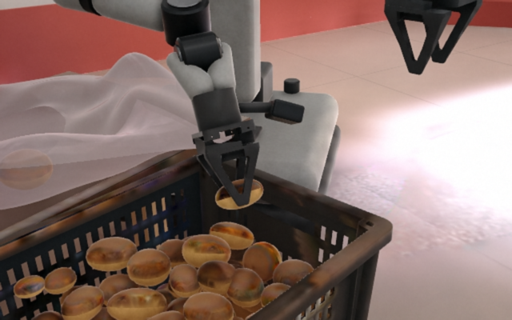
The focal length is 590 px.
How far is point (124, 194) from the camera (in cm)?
81.2
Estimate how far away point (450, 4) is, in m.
0.594
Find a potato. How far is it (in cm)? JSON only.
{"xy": [82, 306], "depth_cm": 71.0}
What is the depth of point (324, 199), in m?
0.787
